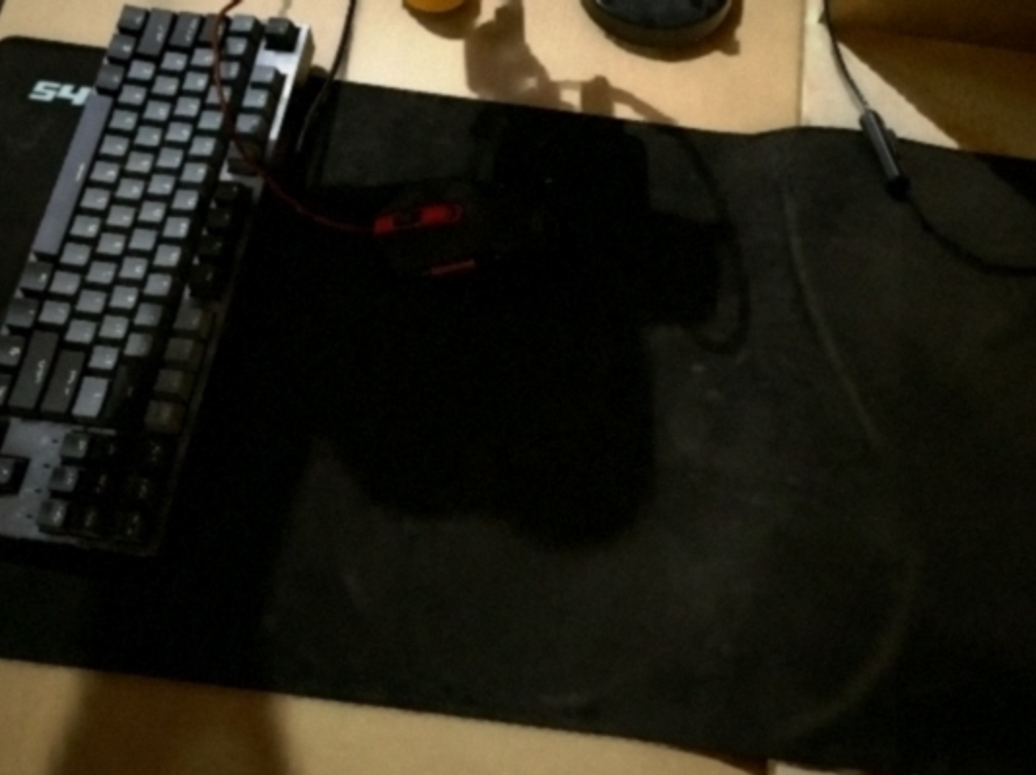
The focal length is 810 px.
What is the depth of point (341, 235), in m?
0.537
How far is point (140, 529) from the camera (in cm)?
43.8
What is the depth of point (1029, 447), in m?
0.502
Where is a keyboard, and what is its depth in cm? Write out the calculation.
Location: (90, 348)
Endpoints: (54, 543), (205, 13)
Span in the image = √((205 - 54)² + (543 - 13)²) = 551 px
Physical span ≈ 35.1 cm
Distance from the camera = focal length · physical span / span in the image = 810 · 35.1 / 551 = 51.6 cm
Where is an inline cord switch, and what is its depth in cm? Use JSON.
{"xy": [900, 181], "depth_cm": 53.5}
